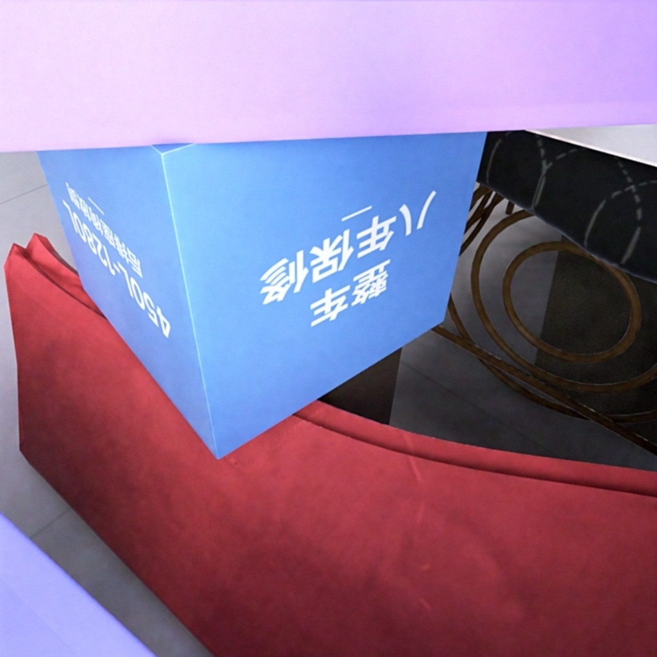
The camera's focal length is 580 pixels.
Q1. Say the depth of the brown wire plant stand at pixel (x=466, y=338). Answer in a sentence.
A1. Relative to the camera, the brown wire plant stand at pixel (x=466, y=338) sits at a depth of 101.9 cm.

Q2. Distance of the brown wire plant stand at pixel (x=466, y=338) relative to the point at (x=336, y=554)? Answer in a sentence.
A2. Measured point to point, the point at (x=336, y=554) and the brown wire plant stand at pixel (x=466, y=338) are 54.7 cm apart.

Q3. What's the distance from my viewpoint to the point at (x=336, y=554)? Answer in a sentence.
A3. Measured from the camera, the point at (x=336, y=554) is 56.7 cm away.

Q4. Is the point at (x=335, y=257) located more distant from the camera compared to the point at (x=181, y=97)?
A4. yes

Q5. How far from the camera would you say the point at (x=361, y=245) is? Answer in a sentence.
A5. The depth of the point at (x=361, y=245) is 47.8 cm.

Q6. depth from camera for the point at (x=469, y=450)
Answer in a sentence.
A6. The range from the camera to the point at (x=469, y=450) is 53.7 cm.

